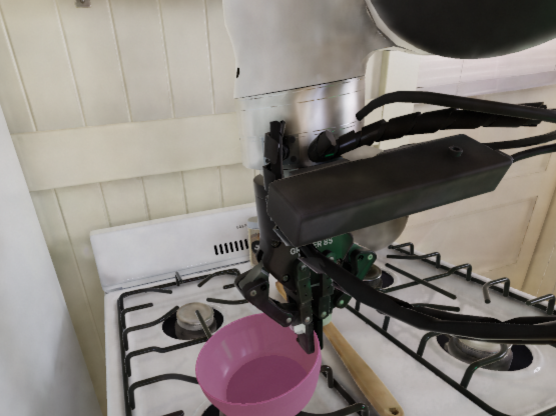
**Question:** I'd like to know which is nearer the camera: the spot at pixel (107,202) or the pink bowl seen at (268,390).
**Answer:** the pink bowl seen at (268,390)

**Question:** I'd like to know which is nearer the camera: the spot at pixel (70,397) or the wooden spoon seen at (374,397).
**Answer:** the wooden spoon seen at (374,397)

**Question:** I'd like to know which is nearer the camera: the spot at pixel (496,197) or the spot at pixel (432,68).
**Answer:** the spot at pixel (432,68)

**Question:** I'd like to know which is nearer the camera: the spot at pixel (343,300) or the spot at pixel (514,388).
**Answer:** the spot at pixel (343,300)

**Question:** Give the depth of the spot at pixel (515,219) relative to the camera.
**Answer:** 58.7 inches

